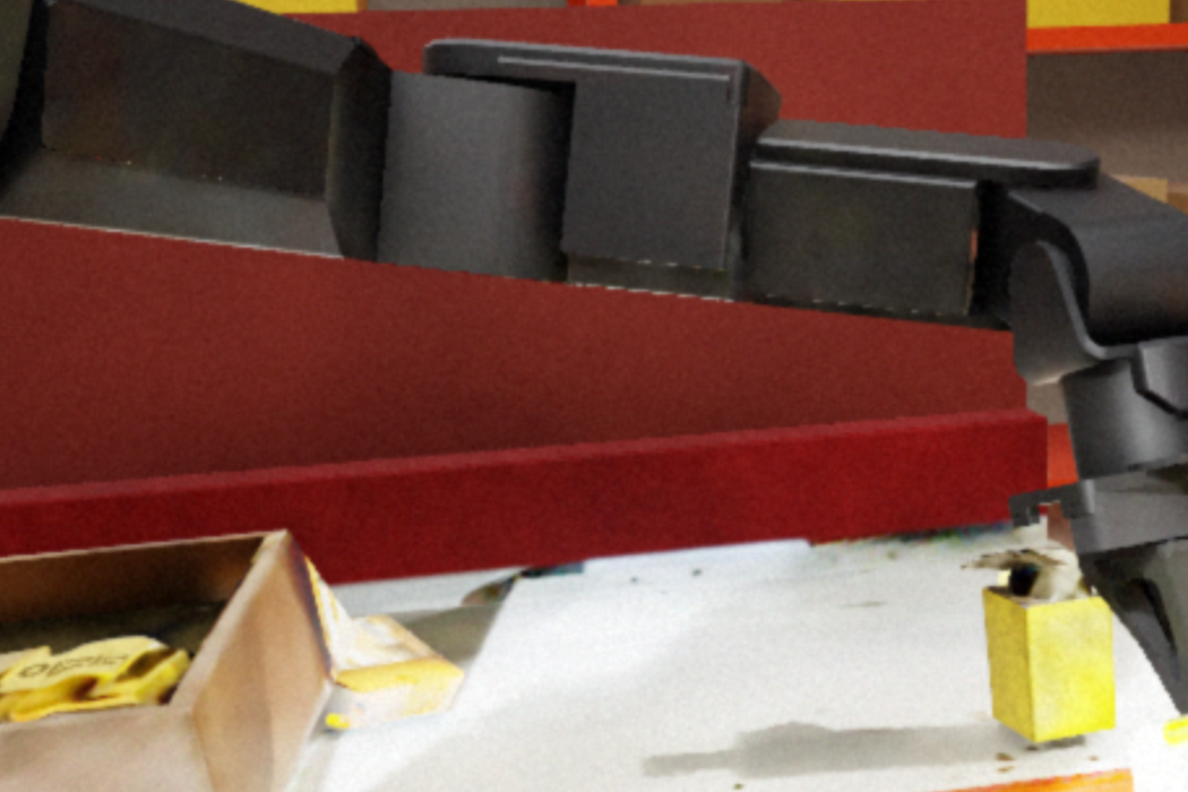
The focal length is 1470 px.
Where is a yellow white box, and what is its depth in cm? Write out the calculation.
Pixel: (381, 689)
Opposite edges: (343, 664), (450, 702)
Span in the image = sqrt((450 - 343)^2 + (702 - 664)^2) = 114 px
Actual span: about 7.0 cm
Depth = focal length * actual span / span in the image = 1470 * 7.0 / 114 = 90.3 cm
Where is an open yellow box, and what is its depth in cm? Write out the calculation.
Pixel: (1072, 681)
Opposite edges: (1027, 547), (1067, 736)
Span in the image = sqrt((1067 - 1027)^2 + (736 - 547)^2) = 193 px
Actual span: about 10.4 cm
Depth = focal length * actual span / span in the image = 1470 * 10.4 / 193 = 79.2 cm
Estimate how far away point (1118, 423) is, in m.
0.580
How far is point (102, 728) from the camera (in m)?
0.621
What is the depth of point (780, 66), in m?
1.098
